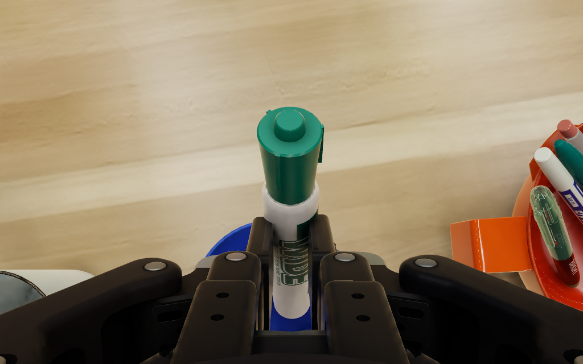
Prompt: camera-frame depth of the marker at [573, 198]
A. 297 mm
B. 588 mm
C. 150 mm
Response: A

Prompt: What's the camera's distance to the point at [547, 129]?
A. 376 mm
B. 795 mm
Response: A

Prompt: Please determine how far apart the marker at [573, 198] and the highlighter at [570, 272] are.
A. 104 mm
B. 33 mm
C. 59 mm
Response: C

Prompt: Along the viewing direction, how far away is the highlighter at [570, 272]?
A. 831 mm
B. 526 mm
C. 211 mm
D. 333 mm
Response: D

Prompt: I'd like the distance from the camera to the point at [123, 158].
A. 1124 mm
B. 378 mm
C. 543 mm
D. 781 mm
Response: B

